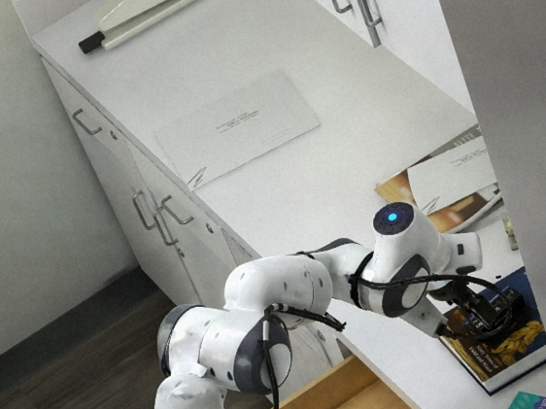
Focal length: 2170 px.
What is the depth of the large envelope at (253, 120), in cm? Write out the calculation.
Physical size ~ 30.0 cm
Endpoints: (171, 162), (300, 97)
Apparent size = sqrt((300 - 171)**2 + (162 - 97)**2) = 144 px
Distance from the camera = focal length * physical size / apparent size = 2170 * 30.0 / 144 = 452.1 cm
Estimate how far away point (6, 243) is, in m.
5.29
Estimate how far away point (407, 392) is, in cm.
380.4
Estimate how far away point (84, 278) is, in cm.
545.1
